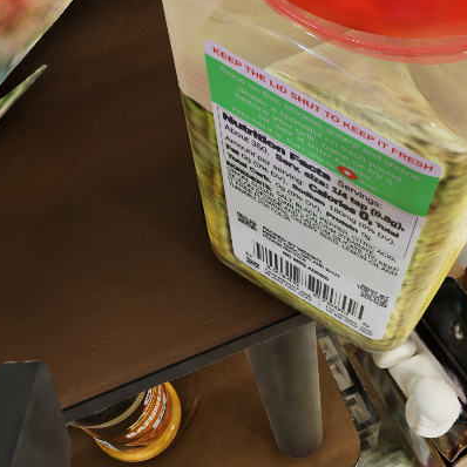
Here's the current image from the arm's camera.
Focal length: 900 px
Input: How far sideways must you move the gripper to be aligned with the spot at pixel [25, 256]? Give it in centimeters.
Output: 8.6 centimeters to the left
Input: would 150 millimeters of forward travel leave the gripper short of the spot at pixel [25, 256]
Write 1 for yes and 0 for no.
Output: 0
